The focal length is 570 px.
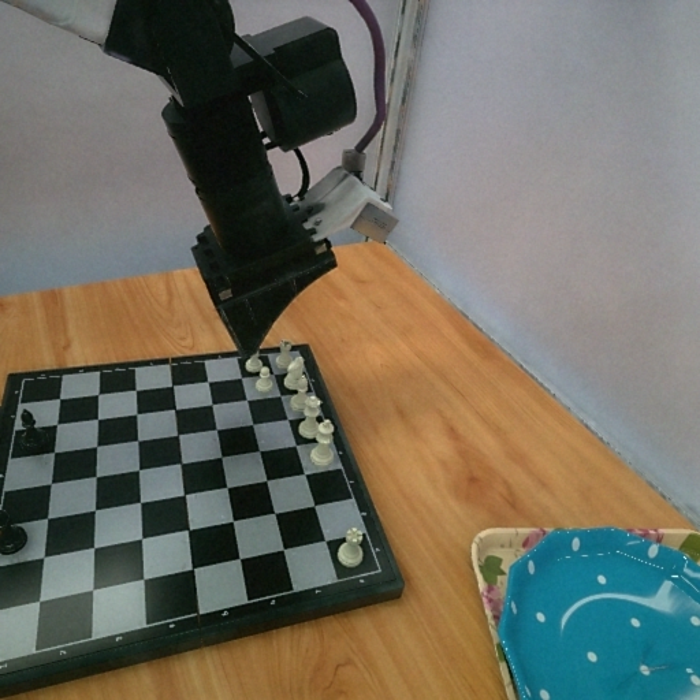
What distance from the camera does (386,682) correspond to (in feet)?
1.21

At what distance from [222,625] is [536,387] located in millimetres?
409

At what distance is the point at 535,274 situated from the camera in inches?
25.70

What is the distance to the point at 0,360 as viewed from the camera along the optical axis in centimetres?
55.6

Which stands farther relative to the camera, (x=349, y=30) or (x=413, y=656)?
(x=349, y=30)

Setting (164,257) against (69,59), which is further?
(164,257)

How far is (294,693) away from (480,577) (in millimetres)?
151

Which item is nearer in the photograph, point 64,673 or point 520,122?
point 64,673

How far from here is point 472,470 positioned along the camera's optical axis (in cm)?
51.9

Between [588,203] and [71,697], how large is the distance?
0.59 metres

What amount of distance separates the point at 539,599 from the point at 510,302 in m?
0.38

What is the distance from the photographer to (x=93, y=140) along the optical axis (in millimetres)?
651

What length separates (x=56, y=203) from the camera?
673 mm

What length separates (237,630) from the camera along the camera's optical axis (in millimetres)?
371

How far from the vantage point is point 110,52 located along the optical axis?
0.30 m

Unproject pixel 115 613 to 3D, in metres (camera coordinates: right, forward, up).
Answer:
(-0.151, 0.366, -0.169)

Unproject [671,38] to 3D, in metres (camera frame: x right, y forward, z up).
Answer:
(0.265, 0.469, 0.256)
